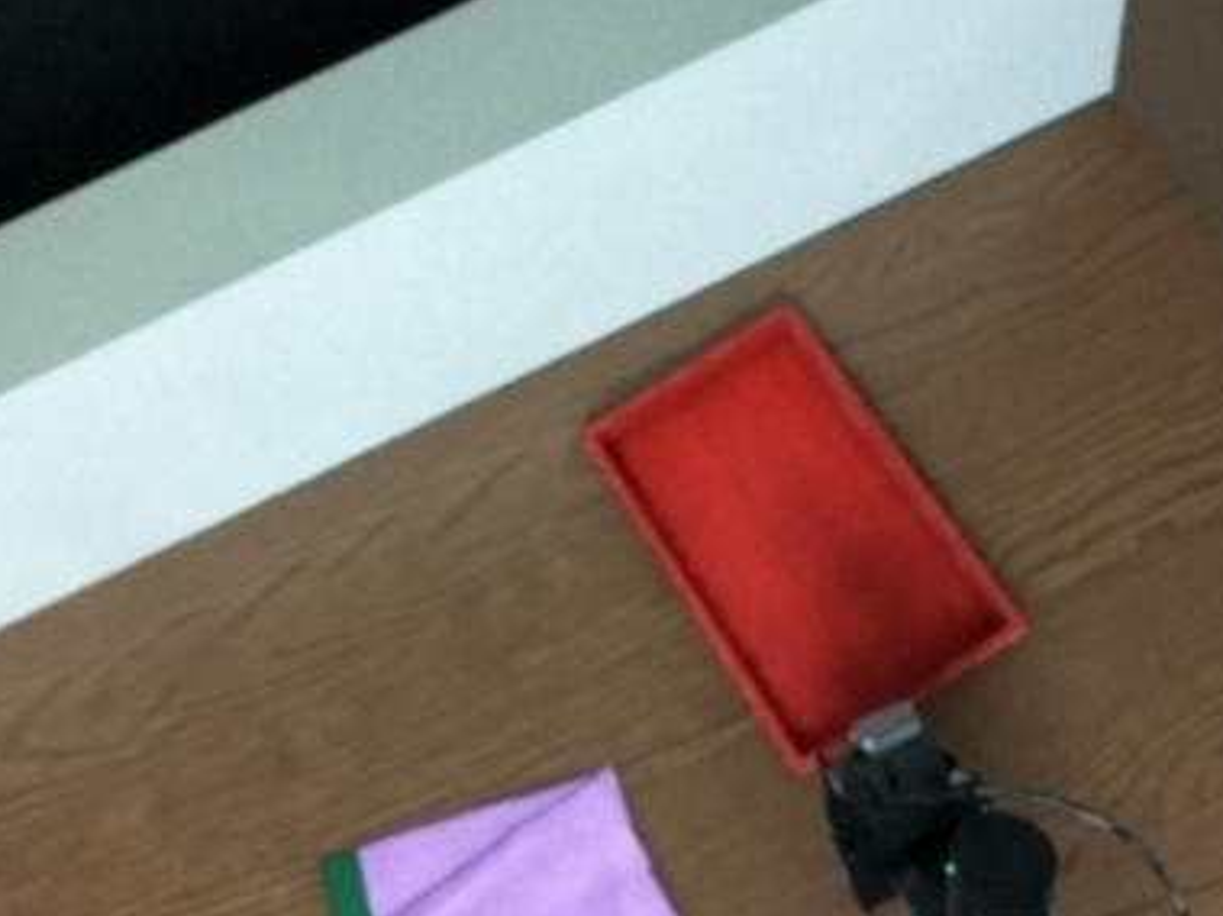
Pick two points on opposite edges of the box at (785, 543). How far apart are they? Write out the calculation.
Actual size ≈ 20.4 cm
Opposite edges: (689, 606), (907, 464)
Size in the image = √((907 − 689)² + (606 − 464)²) = 260 px
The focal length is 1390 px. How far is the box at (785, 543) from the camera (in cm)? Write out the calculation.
Depth = focal length × actual size ÷ size in the image = 1390 × 20.4 ÷ 260 = 109.1 cm
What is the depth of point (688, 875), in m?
1.051
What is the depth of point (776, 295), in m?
1.206
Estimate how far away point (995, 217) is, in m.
1.198
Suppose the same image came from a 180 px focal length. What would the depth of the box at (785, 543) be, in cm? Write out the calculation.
Depth = focal length × actual size ÷ size in the image = 180 × 20.4 ÷ 260 = 14.1 cm
